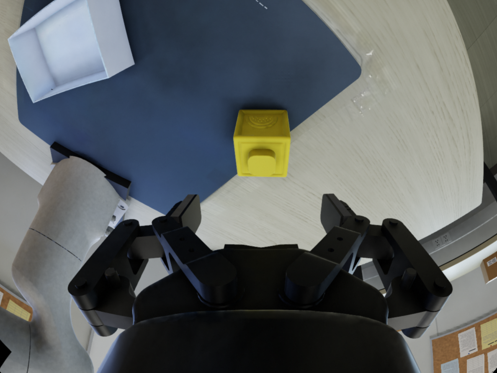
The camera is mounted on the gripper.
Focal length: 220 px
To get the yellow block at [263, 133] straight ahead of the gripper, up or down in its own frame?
up
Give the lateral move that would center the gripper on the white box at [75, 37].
left 0.207 m
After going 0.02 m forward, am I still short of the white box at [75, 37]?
yes
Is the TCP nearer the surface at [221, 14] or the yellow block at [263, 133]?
the yellow block at [263, 133]
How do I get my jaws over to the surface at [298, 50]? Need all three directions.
right 0.034 m; up 0.124 m; forward 0.060 m
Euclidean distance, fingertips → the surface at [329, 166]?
roughly 0.164 m
